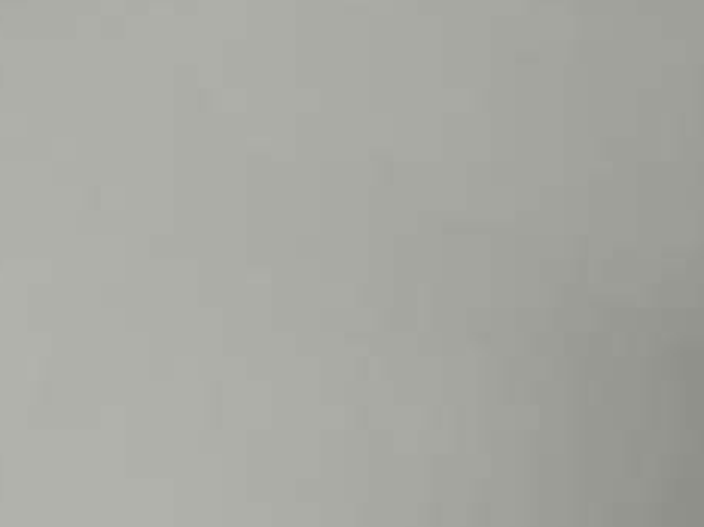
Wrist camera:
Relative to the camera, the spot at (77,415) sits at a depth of 289 mm.
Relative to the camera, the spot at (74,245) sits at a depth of 281 mm.
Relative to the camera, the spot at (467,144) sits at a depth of 278 mm.
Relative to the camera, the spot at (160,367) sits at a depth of 287 mm.
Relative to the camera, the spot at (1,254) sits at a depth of 281 mm.
